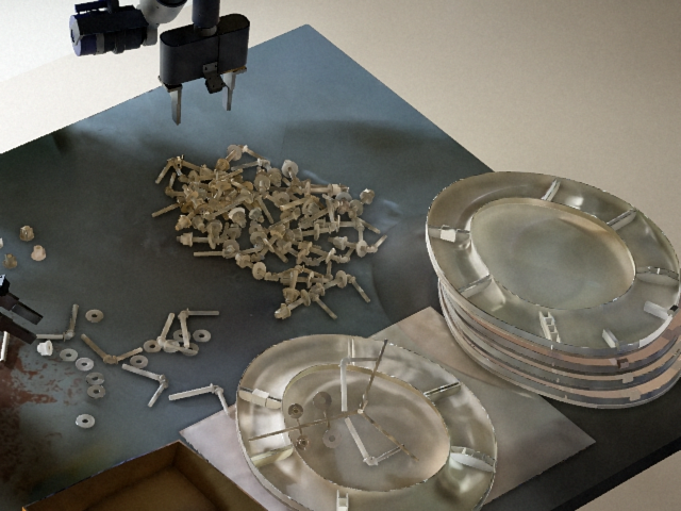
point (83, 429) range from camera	13.7 ft
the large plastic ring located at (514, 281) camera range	14.3 ft
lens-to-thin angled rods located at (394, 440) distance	13.6 ft
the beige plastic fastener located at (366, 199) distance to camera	15.1 ft
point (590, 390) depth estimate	13.9 ft
